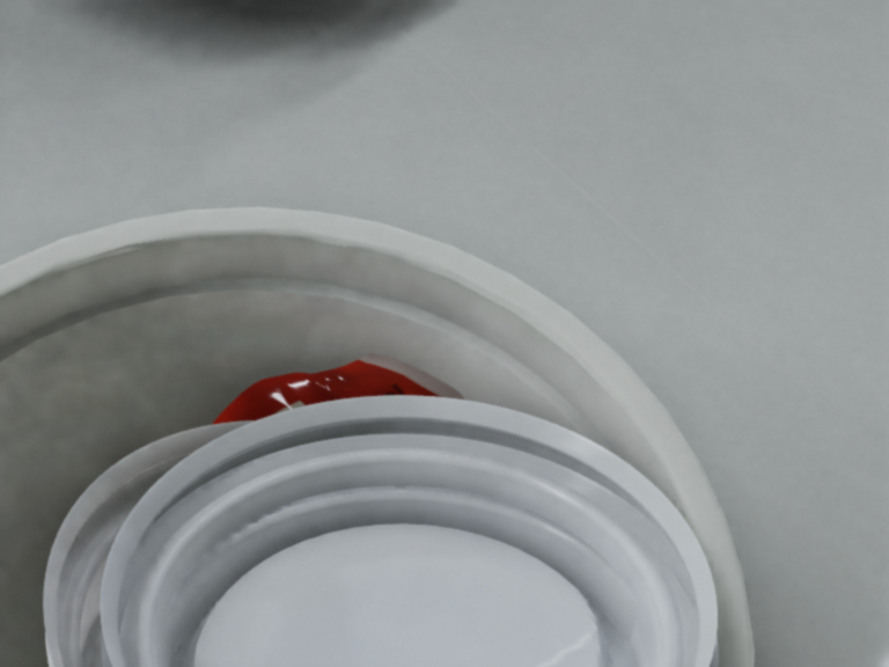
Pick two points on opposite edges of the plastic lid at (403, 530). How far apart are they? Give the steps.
Real span ≈ 8.9 cm
Opposite edges: (119, 530), (691, 530)
Span in pixels = 691 − 119 = 572 px
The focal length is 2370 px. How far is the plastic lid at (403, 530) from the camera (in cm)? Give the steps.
Distance from the camera = focal length × real span ÷ span in pixels = 2370 × 8.9 ÷ 572 = 36.9 cm
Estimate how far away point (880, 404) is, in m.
0.450
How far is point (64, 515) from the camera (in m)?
0.417
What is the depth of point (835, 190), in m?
0.476
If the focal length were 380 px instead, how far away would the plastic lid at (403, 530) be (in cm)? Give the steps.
Distance from the camera = focal length × real span ÷ span in pixels = 380 × 8.9 ÷ 572 = 5.9 cm
